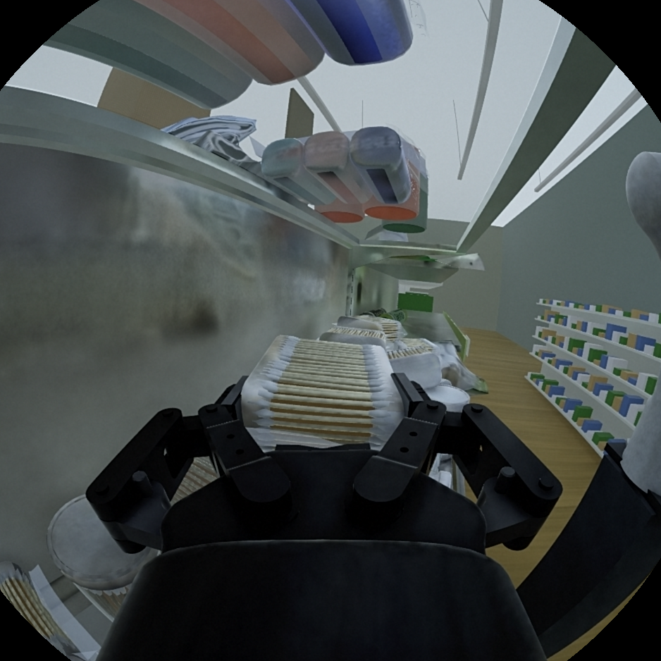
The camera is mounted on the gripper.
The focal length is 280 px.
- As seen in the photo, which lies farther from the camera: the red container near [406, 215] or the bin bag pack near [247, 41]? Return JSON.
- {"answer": "red container"}
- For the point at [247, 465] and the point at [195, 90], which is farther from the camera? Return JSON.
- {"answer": "point at [195, 90]"}
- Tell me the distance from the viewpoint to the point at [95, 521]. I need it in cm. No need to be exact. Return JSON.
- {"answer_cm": 7}
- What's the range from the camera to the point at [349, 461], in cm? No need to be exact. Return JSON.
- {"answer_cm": 8}
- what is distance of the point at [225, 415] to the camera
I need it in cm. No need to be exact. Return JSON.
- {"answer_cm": 10}
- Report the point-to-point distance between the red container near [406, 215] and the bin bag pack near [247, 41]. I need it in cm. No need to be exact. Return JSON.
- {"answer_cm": 30}
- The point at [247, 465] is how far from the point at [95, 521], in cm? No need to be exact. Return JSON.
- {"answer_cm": 10}
